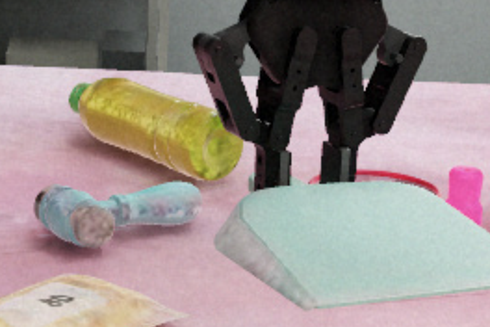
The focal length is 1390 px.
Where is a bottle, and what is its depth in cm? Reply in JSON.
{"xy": [121, 108], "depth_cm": 123.3}
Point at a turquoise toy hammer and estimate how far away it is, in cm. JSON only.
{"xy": [151, 207], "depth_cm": 104.0}
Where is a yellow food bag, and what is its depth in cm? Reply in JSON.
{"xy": [73, 307], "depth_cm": 82.9}
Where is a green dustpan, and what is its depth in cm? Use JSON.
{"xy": [292, 257], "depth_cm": 66.8}
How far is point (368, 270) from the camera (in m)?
0.667
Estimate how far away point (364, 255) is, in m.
0.680
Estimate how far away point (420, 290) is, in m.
0.656
